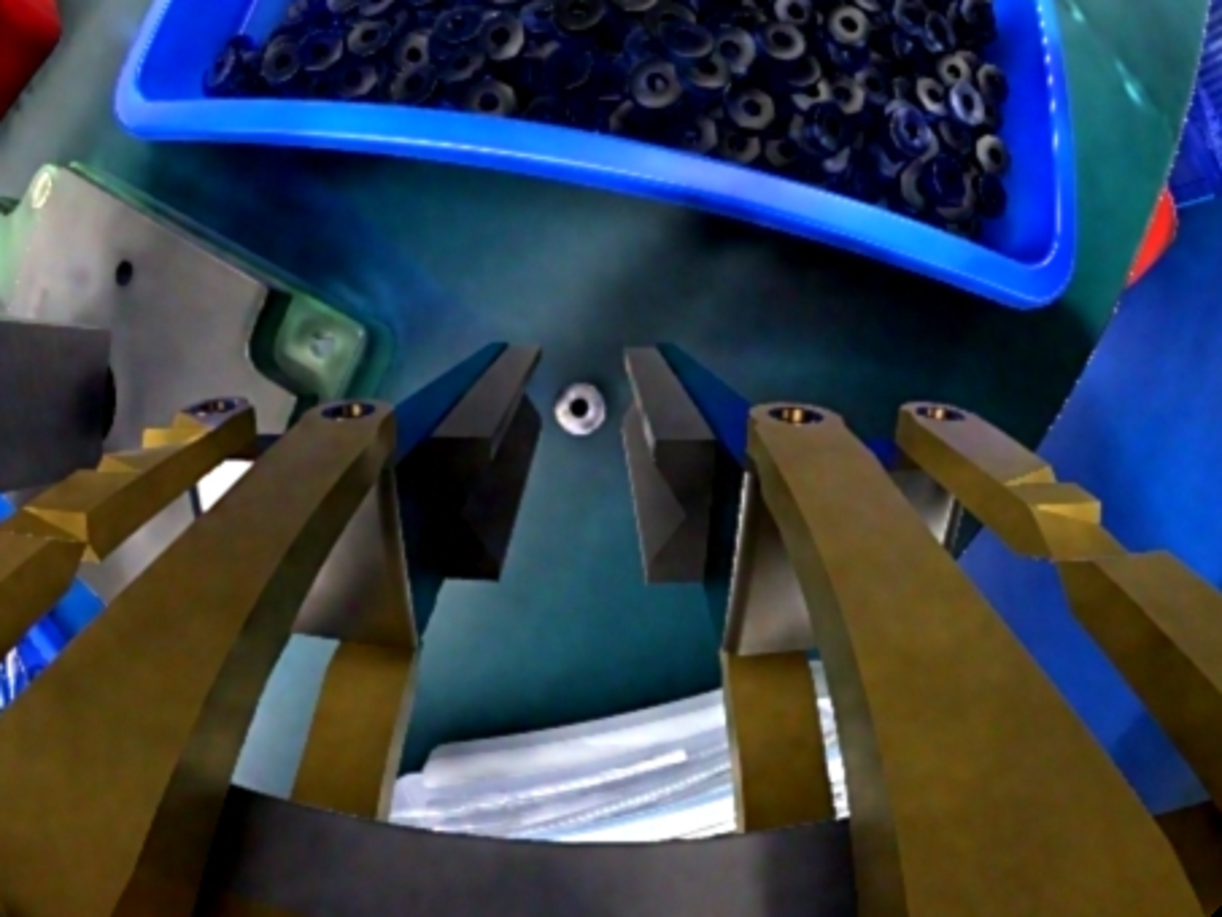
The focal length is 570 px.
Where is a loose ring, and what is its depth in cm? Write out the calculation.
Position in the image: (589, 397)
Endpoints: (561, 426), (598, 388)
Size in the image = √((598 − 561)² + (426 − 388)²) = 53 px
True size ≈ 1.5 cm
Depth = focal length × true size / size in the image = 570 × 1.5 / 53 = 16.1 cm
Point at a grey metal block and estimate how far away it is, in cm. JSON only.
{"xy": [36, 373], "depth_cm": 10.2}
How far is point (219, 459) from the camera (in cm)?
5.0
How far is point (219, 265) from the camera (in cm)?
12.9
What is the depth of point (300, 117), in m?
0.122
